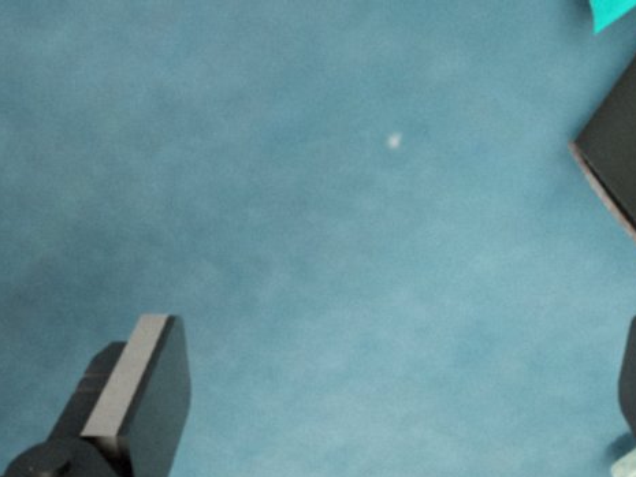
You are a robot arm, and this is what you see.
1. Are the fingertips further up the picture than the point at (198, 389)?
yes
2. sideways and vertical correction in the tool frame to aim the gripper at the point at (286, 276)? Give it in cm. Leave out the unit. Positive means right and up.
[-3.9, -7.3]
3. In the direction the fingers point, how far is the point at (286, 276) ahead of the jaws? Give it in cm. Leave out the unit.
16.7
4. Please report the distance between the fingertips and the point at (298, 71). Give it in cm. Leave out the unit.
16.0
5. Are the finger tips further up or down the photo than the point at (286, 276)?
down
